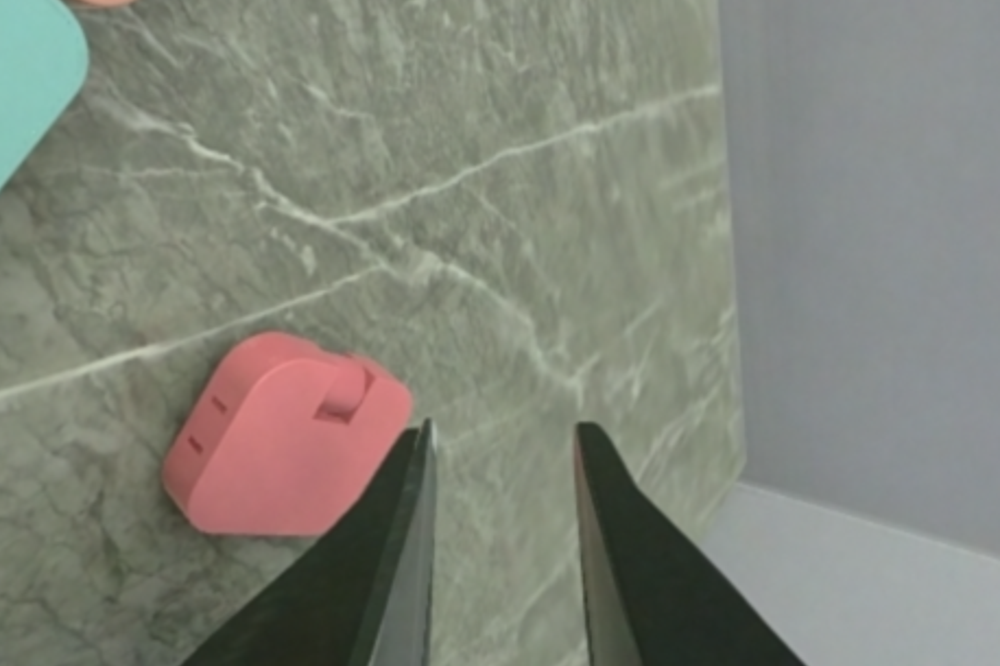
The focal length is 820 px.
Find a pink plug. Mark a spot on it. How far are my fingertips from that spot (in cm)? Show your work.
Where the fingertips would meet: pixel (513, 500), depth ≈ 15.3 cm
Pink plug: pixel (267, 461), depth ≈ 22.8 cm
Ahead = object depth - fingertip depth = 22.8 - 15.3 = 7.5 cm
Right of the fingertips ≈ -6.8 cm
Down from the fingertips ≈ 0.5 cm
Distance = √(ahead² + right² + down²) = √(7.5² + (-6.8)² + 0.5²) = 10.1 cm
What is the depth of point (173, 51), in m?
0.207
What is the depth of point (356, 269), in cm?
27.4
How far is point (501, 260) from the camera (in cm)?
34.0
